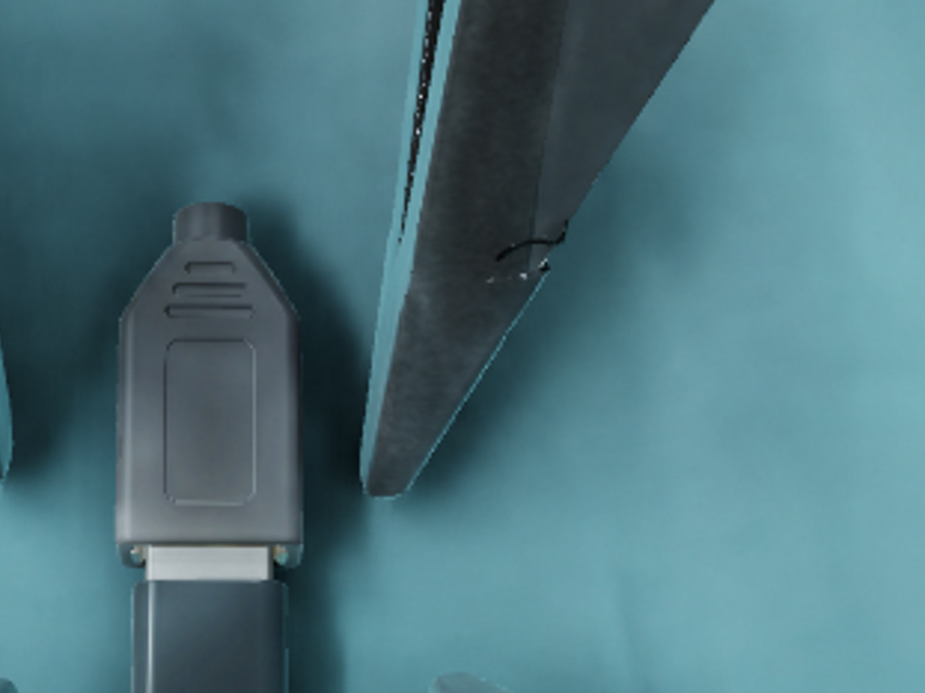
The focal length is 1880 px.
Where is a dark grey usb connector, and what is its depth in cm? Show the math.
Location: (194, 471)
Endpoints: (118, 385), (302, 385)
Size in pixels = 302 − 118 = 184 px
True size ≈ 1.7 cm
Depth = focal length × true size ÷ size in pixels = 1880 × 1.7 ÷ 184 = 17.4 cm
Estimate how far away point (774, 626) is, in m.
0.18
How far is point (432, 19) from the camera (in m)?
0.17
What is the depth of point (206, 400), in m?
0.18
